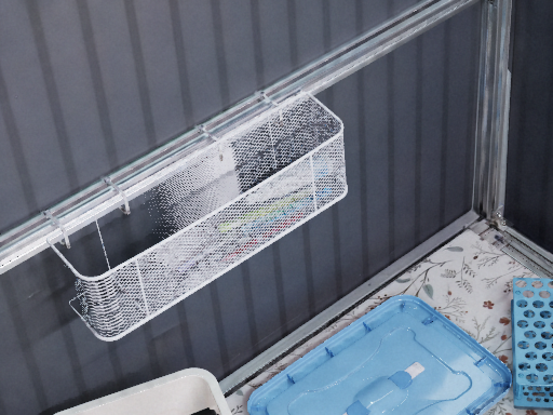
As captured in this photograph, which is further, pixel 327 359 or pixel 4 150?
pixel 327 359

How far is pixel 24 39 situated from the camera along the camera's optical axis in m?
1.30

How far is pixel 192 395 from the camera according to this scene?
165.2 cm

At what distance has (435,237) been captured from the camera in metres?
2.05

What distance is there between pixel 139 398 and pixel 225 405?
0.12m

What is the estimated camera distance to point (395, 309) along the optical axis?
6.282 feet

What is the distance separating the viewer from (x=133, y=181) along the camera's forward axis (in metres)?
1.48

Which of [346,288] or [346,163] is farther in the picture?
[346,288]

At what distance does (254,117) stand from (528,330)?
538 millimetres

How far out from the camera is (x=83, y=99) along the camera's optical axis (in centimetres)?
140.3

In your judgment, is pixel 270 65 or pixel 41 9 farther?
pixel 270 65

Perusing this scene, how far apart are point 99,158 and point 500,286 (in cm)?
75.0

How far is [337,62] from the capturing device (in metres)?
1.63

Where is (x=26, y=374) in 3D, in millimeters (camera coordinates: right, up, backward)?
(-319, -213, -1584)

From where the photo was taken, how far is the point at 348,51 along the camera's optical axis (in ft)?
5.43

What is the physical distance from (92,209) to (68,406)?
346mm

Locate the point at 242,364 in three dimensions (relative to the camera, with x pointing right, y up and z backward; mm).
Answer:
(-52, -239, -1887)
